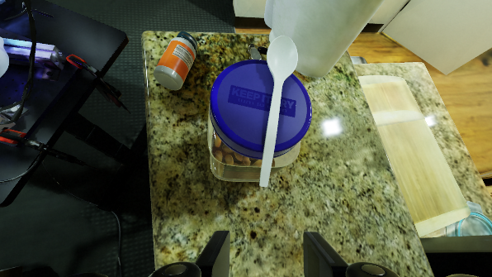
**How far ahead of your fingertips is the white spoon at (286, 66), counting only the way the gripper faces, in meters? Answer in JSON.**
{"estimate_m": 0.119}

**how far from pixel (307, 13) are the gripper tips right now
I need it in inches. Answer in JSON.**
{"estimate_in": 15.9}

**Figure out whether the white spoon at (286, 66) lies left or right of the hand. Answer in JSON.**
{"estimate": "right"}

